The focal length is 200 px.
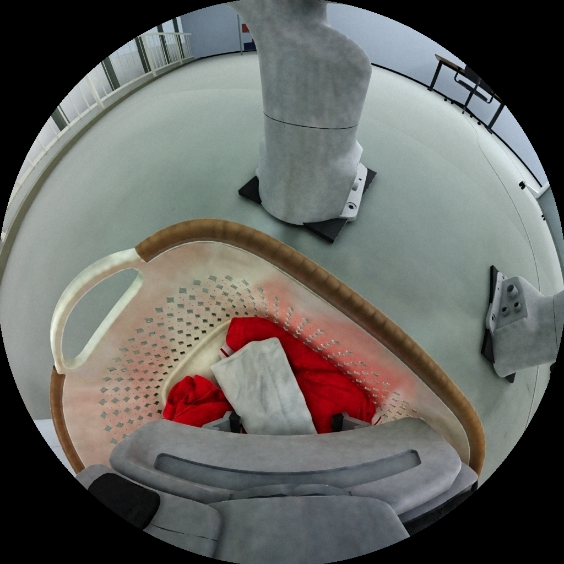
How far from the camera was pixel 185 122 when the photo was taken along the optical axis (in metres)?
0.439

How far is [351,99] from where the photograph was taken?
11.3 centimetres

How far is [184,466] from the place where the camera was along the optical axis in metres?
0.061

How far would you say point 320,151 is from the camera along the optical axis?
0.168m

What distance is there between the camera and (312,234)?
270 millimetres

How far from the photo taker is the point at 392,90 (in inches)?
29.81

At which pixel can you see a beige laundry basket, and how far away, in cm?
(435, 394), 6.9 cm

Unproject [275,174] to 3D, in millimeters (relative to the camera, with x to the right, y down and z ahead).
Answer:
(-8, -131, 216)

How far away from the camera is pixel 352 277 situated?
0.812 feet

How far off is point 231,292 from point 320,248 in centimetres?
14.7

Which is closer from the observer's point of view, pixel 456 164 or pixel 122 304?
pixel 122 304

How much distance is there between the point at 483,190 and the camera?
361 millimetres

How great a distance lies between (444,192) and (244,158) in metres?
0.473

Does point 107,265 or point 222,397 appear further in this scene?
point 222,397

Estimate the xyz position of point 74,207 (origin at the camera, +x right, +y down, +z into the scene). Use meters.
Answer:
(-0.654, -0.235, 0.333)

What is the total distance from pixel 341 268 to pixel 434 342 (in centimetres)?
18.0

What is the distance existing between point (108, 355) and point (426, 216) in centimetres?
49.1

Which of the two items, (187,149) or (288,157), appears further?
(187,149)
